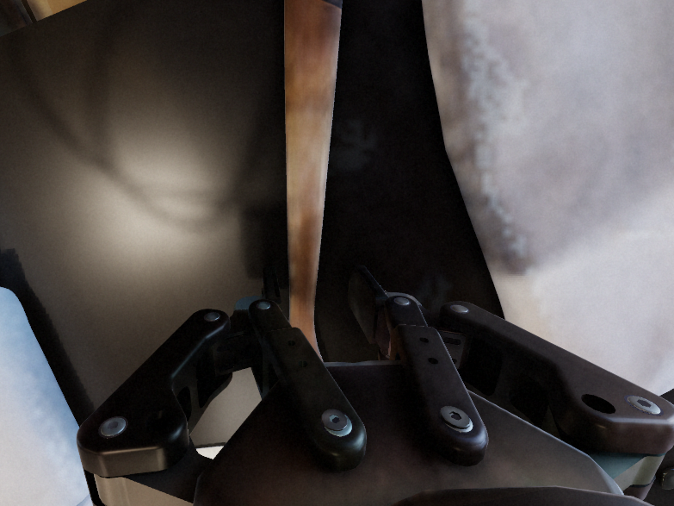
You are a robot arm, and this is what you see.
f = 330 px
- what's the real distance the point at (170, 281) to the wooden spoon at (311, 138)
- Around 102 mm.
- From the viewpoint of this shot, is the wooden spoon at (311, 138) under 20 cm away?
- Yep.
